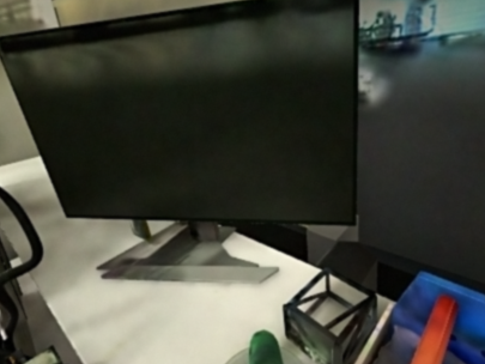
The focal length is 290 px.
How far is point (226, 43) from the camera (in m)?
0.426
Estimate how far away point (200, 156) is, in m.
0.507
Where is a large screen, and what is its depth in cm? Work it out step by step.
Position in the image: (256, 132)
Endpoints: (175, 9), (215, 282)
Span in pixels = sqrt((215 - 175)^2 + (282 - 9)^2) = 276 px
Physical span: about 45.8 cm
Depth = focal length * physical span / span in pixels = 290 * 45.8 / 276 = 48.1 cm
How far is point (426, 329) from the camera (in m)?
0.260
